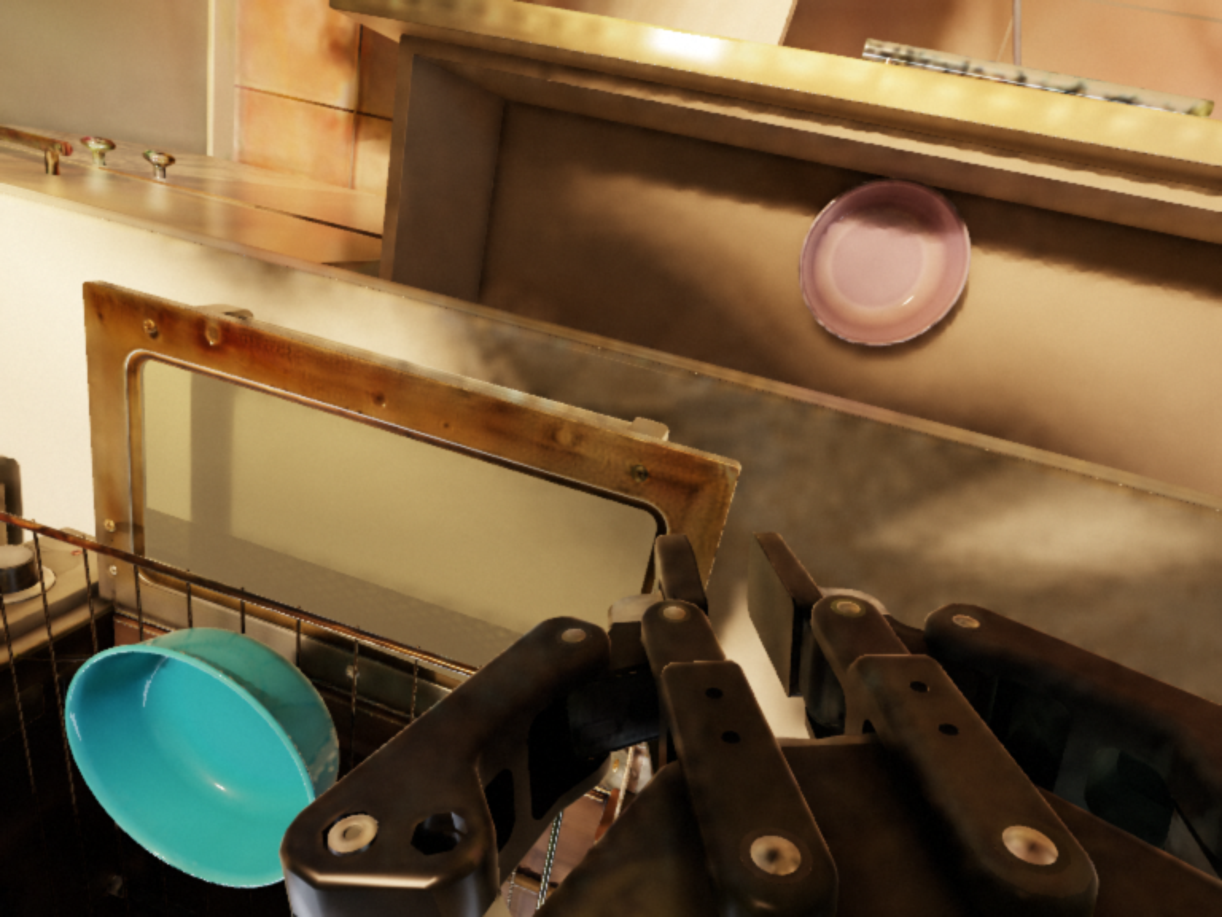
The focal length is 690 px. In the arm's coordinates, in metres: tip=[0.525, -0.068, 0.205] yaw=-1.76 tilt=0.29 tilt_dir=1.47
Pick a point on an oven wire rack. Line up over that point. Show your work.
Oven wire rack: at (419, 653)
Spot straight below the gripper: (755, 395)
Error right in the picture ≈ -0.117 m
Error up in the picture ≈ -0.073 m
Picture right, in the arm's axes = (cos(yaw), sin(yaw)) = (cos(-1.76), sin(-1.76)) = (-0.188, -0.982)
Picture up, in the arm's axes = (-sin(yaw), cos(yaw)) = (0.982, -0.188)
Move = error right * picture right + error up * picture up = -0.117 * (-0.188, -0.982) + (-0.073) * (0.982, -0.188) = (-0.050, 0.129) m
New position = tip + move = (0.525, -0.068) + (-0.050, 0.129) = (0.475, 0.061) m
Distance to move = sqrt((-0.050)^2 + 0.129^2) = 0.138 m
Lined up already (within 0.02 m)? 0.138 >= 0.02, so no
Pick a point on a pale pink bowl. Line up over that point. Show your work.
Pale pink bowl: at (866, 279)
Spot straight below the gripper: (755, 395)
Error right in the picture ≈ 0.071 m
Error up in the picture ≈ 0.047 m
Picture right, in the arm's axes = (cos(yaw), sin(yaw)) = (cos(-1.76), sin(-1.76)) = (-0.188, -0.982)
Picture up, in the arm's axes = (-sin(yaw), cos(yaw)) = (0.982, -0.188)
Move = error right * picture right + error up * picture up = 0.071 * (-0.188, -0.982) + 0.047 * (0.982, -0.188) = (0.033, -0.079) m
New position = tip + move = (0.525, -0.068) + (0.033, -0.079) = (0.558, -0.147) m
Distance to move = sqrt(0.033^2 + (-0.079)^2) = 0.086 m
Lined up already (within 0.02 m)? 0.086 >= 0.02, so no
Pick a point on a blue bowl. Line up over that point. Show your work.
Blue bowl: at (229, 788)
Spot straight below the gripper: (755, 395)
Error right in the picture ≈ -0.221 m
Error up in the picture ≈ -0.159 m
Picture right, in the arm's axes = (cos(yaw), sin(yaw)) = (cos(-1.76), sin(-1.76)) = (-0.188, -0.982)
Picture up, in the arm's axes = (-sin(yaw), cos(yaw)) = (0.982, -0.188)
Move = error right * picture right + error up * picture up = -0.221 * (-0.188, -0.982) + (-0.159) * (0.982, -0.188) = (-0.115, 0.247) m
New position = tip + move = (0.525, -0.068) + (-0.115, 0.247) = (0.410, 0.179) m
Distance to move = sqrt((-0.115)^2 + 0.247^2) = 0.272 m
Lined up already (within 0.02 m)? 0.272 >= 0.02, so no
